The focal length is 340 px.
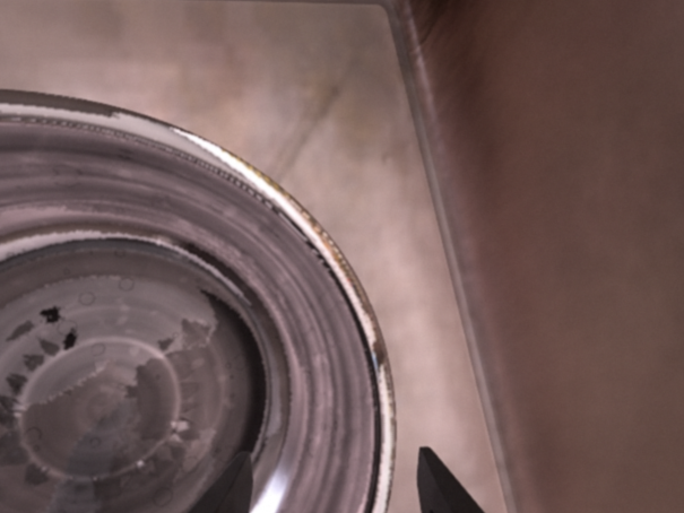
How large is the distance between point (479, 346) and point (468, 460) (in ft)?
0.231

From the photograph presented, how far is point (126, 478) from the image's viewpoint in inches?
5.62

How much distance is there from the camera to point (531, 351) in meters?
0.190

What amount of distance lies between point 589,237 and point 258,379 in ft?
0.524

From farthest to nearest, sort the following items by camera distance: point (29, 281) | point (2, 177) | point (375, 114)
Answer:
point (375, 114), point (29, 281), point (2, 177)

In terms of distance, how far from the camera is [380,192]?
0.204 m

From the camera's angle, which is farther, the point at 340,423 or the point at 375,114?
the point at 375,114

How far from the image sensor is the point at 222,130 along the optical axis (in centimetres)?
17.5

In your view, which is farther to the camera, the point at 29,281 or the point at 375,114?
the point at 375,114

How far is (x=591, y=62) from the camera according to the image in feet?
0.429

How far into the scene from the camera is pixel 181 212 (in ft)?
0.449

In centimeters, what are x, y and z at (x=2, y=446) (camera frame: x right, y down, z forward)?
(-12.7, 7.1, 12.9)

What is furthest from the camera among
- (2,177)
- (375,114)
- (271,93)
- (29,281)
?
(375,114)

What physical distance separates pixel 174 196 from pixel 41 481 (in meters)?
0.122

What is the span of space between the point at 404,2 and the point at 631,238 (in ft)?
0.594

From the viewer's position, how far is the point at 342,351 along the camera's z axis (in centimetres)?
13.4

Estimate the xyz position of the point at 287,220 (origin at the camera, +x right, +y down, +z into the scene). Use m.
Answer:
(-0.018, -0.012, 0.113)

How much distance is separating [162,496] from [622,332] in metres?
0.206

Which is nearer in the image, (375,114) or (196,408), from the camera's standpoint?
(196,408)

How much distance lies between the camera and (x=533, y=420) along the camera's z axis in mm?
201

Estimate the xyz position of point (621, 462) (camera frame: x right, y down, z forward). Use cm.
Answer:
(12.8, 9.4, 15.9)

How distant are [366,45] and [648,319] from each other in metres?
0.196

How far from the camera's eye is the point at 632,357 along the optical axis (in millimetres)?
144
